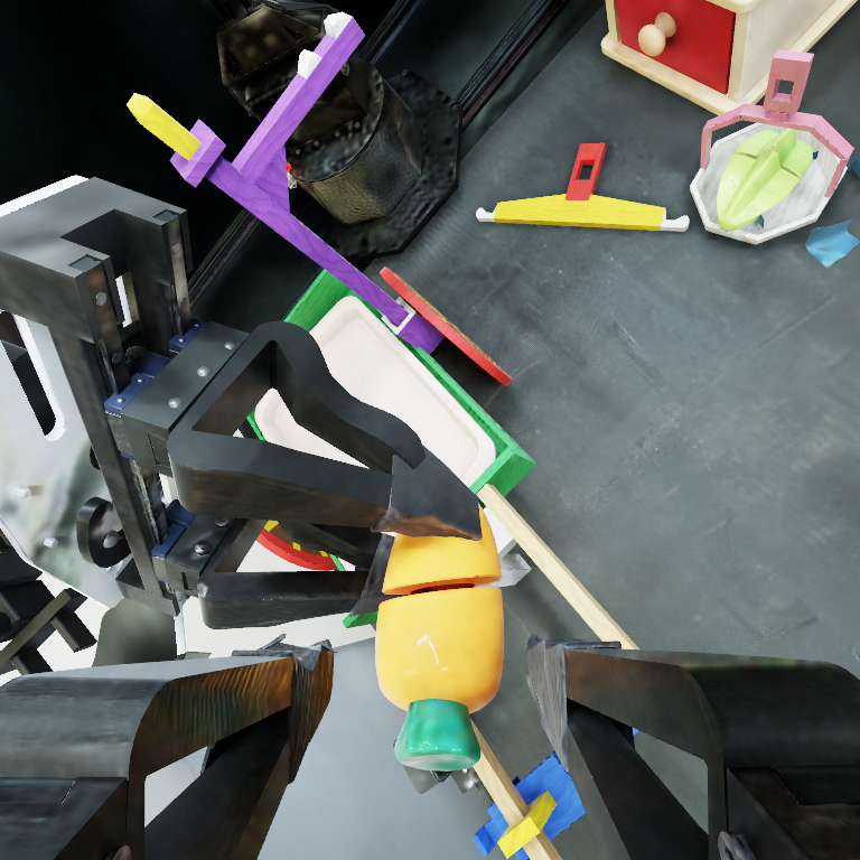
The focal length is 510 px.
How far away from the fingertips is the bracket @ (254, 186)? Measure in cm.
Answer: 23.7
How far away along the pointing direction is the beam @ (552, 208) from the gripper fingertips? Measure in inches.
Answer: 13.4
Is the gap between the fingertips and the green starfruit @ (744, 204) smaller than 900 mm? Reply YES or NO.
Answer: YES
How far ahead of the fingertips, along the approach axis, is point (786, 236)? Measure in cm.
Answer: 26.0
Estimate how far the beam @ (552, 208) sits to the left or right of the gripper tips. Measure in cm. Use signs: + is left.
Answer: -11.2
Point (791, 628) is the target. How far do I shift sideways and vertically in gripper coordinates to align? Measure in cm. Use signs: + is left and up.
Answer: [-24.8, -8.5]
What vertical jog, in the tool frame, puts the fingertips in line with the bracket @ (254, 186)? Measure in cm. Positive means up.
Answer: 17.7
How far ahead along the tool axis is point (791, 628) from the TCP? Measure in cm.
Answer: 21.3
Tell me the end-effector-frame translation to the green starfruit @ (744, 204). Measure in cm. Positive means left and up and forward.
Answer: [-22.6, 21.3, 24.0]
